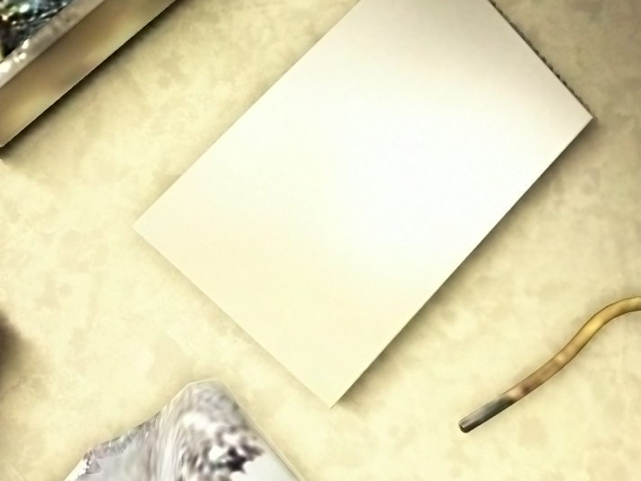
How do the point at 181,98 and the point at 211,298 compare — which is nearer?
the point at 211,298

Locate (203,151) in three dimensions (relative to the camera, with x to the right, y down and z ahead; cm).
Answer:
(-4.1, -3.1, 31.6)

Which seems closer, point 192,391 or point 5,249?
point 192,391

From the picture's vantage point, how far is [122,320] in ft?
1.020

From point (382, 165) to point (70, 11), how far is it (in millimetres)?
106

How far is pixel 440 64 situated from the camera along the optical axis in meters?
0.295

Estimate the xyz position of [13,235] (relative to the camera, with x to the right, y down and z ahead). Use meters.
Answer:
(-0.106, -0.002, 0.315)

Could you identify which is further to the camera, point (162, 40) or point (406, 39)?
point (162, 40)

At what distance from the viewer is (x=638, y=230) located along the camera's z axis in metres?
0.307

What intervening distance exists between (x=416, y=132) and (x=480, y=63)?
3.1 cm

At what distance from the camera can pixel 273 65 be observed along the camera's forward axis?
31.8cm

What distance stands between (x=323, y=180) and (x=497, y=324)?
7.9 cm

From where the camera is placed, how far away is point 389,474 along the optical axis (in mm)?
302

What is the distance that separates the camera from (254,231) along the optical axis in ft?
0.952

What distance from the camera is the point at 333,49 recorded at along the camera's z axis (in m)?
0.296

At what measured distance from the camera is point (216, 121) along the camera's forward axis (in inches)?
12.48

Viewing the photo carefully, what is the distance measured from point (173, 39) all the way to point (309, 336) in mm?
118
